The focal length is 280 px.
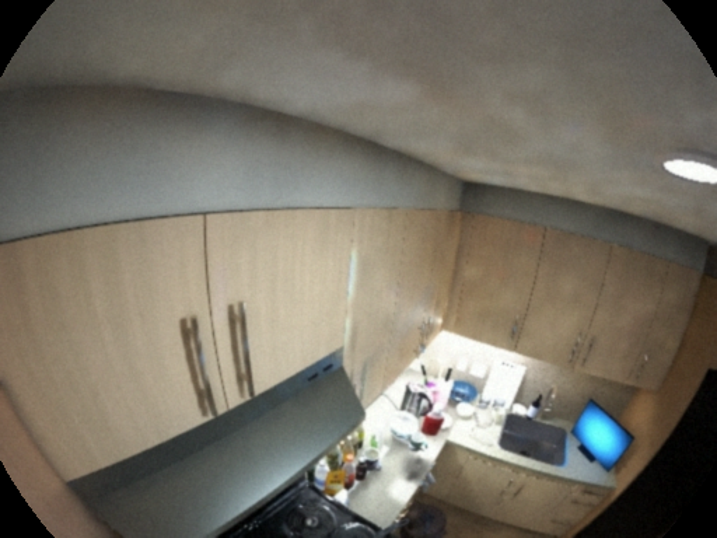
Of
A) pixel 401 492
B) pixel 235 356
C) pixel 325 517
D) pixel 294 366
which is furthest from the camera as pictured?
pixel 401 492

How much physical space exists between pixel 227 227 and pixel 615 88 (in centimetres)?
53.2

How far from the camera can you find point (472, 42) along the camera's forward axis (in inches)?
6.49

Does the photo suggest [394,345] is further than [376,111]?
Yes

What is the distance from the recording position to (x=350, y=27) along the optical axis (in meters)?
0.169

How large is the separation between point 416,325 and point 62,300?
4.144 feet

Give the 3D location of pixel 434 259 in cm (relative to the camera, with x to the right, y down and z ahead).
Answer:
(35.5, -4.2, 126.9)

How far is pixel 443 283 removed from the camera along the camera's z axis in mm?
1485

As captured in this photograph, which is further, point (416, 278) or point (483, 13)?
point (416, 278)

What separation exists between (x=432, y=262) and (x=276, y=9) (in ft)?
3.888

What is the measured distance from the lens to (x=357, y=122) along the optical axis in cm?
50.2

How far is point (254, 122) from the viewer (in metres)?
0.405

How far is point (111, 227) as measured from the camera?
25.5 centimetres

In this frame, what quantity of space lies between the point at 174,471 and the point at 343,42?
703 mm

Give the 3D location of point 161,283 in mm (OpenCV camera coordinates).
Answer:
(-282, 21, 333)

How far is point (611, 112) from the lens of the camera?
0.188 meters

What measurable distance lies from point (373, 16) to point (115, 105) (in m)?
0.329

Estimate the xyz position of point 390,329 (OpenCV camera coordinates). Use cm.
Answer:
(11.8, 22.7, 102.3)

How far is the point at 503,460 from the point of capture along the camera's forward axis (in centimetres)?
128.3

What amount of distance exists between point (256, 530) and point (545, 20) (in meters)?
1.583

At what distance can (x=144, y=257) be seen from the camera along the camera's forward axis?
30.4 centimetres

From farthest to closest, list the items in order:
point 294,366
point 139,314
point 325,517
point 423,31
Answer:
point 325,517 > point 294,366 > point 139,314 > point 423,31

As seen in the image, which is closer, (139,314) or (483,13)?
(483,13)
